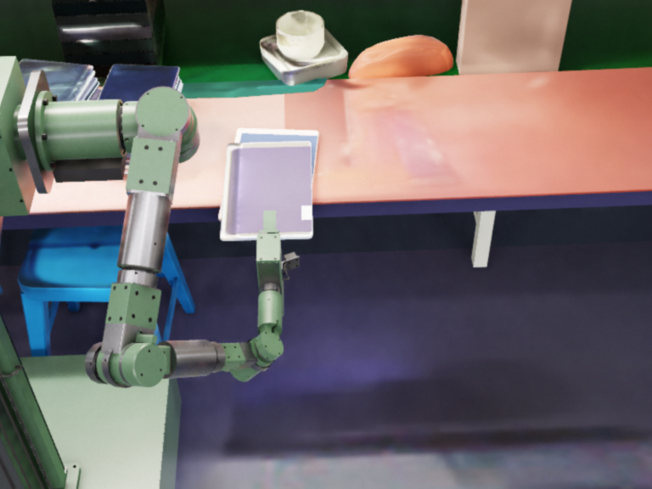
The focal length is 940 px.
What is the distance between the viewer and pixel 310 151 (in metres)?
2.02

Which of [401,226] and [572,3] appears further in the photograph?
[401,226]

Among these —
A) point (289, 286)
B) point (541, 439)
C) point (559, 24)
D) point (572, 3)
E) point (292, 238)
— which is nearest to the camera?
point (292, 238)

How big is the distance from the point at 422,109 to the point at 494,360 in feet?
2.43

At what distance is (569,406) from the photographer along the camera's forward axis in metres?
2.40

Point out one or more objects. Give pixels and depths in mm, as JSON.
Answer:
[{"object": "whitish pot", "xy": [312, 46], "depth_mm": 2227}]

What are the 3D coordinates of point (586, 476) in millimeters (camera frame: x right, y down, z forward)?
(623, 556, 2254)

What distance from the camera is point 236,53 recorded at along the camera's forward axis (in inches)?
92.53

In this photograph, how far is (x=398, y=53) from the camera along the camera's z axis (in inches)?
87.58

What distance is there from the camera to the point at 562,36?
2.20 meters

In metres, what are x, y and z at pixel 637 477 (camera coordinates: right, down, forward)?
(0.744, 0.557, 2.251)

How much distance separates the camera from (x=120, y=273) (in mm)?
1384

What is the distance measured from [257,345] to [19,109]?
21.76 inches

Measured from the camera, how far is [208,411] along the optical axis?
94.42 inches

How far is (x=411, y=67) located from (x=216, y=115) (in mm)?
483

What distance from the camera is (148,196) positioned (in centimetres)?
139.8

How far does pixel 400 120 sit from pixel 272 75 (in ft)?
1.17

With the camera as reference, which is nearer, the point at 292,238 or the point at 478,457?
the point at 292,238
